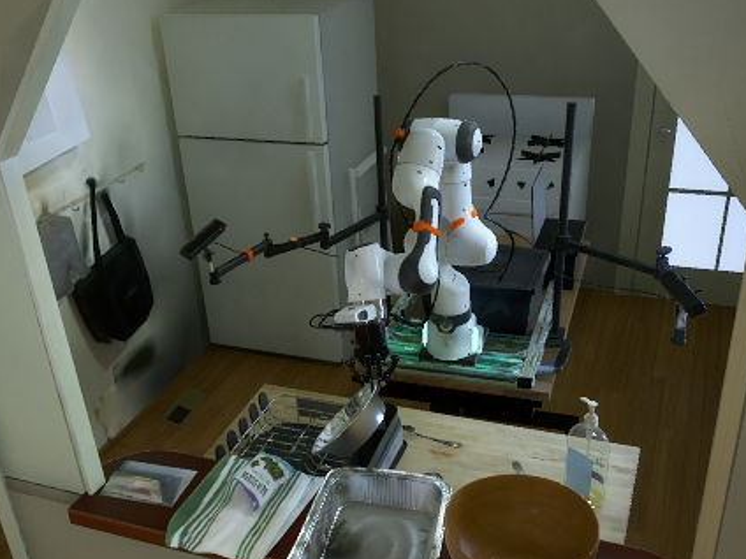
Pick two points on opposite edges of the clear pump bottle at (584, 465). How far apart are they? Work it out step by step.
Real size ≈ 9.7 cm
Opposite edges: (565, 464), (608, 468)
Apparent size = √((608 − 565)² + (468 − 464)²) = 43 px
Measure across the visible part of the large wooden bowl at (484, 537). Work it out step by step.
Real size ≈ 27.9 cm
Opposite edges: (445, 538), (599, 538)
Apparent size = 599 − 445 = 154 px
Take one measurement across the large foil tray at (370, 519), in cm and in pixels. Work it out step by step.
Real size ≈ 26.3 cm
Opposite edges: (306, 519), (441, 544)
Apparent size = √((441 − 306)² + (544 − 519)²) = 137 px
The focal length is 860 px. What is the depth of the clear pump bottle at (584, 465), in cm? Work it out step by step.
Distance from the camera = focal length × real size ÷ apparent size = 860 × 9.7 ÷ 43 = 194.0 cm
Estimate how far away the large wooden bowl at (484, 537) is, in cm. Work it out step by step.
Distance from the camera = focal length × real size ÷ apparent size = 860 × 27.9 ÷ 154 = 155.8 cm
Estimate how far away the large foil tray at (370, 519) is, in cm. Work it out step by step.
Distance from the camera = focal length × real size ÷ apparent size = 860 × 26.3 ÷ 137 = 165.1 cm
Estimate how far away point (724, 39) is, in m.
1.00
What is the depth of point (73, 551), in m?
2.00
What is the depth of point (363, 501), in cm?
180.2
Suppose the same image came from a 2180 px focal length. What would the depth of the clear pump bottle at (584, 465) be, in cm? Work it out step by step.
Distance from the camera = focal length × real size ÷ apparent size = 2180 × 9.7 ÷ 43 = 491.8 cm
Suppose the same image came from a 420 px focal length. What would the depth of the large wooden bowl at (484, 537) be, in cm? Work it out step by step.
Distance from the camera = focal length × real size ÷ apparent size = 420 × 27.9 ÷ 154 = 76.1 cm
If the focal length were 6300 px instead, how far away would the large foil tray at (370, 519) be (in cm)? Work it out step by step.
Distance from the camera = focal length × real size ÷ apparent size = 6300 × 26.3 ÷ 137 = 1209.4 cm
